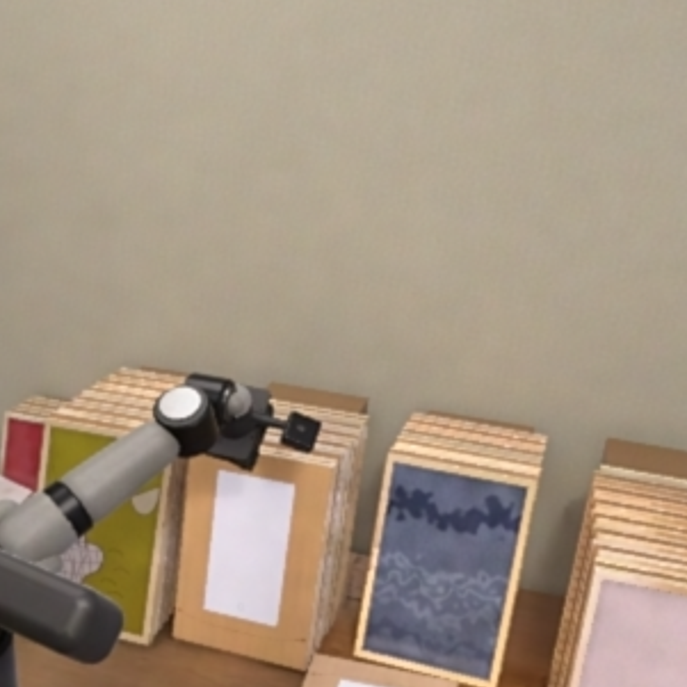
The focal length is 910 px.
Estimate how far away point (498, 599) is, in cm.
127.4
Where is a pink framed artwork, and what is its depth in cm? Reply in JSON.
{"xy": [679, 663], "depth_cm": 102.8}
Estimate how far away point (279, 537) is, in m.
1.272
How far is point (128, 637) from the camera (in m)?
1.344
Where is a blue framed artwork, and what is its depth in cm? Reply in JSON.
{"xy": [425, 612], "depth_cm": 130.8}
